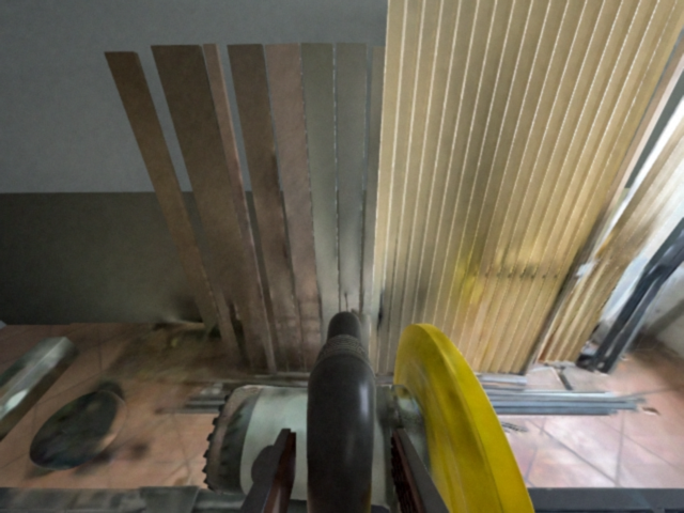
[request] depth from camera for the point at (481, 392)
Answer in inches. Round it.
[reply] 7 inches
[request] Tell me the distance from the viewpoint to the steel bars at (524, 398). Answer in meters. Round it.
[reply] 1.45 meters
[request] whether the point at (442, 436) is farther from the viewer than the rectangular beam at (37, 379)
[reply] nope
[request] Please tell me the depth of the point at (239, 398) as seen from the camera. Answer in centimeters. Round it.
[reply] 27 centimeters
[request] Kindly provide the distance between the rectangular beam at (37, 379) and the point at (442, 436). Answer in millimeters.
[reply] 976 millimeters
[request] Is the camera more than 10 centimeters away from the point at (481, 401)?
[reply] yep
